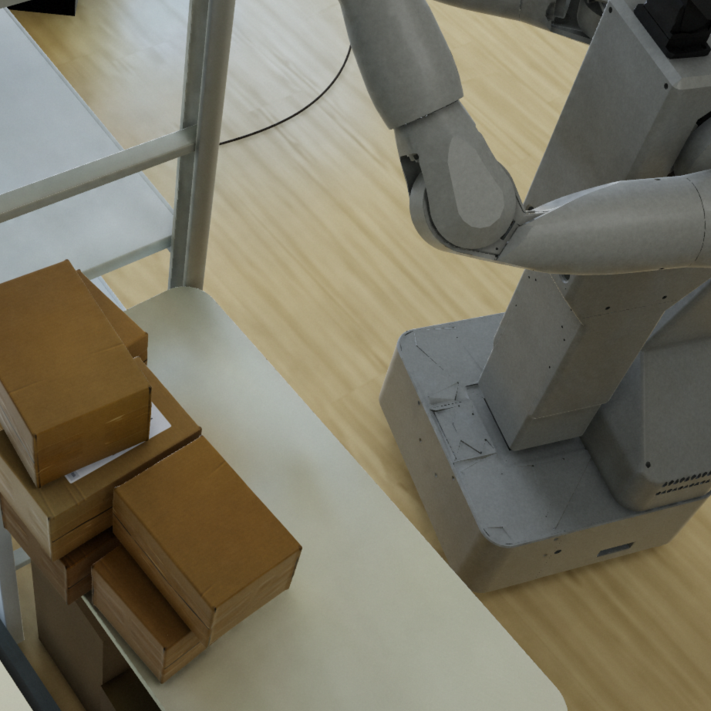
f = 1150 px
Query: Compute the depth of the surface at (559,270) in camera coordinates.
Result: 1.40 m
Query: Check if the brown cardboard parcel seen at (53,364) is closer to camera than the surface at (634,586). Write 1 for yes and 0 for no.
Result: 1
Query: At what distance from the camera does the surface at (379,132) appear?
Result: 3.01 m
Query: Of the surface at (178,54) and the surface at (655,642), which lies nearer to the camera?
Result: the surface at (655,642)
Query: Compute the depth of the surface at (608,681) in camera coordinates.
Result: 2.20 m
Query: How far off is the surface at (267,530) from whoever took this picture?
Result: 1.20 m
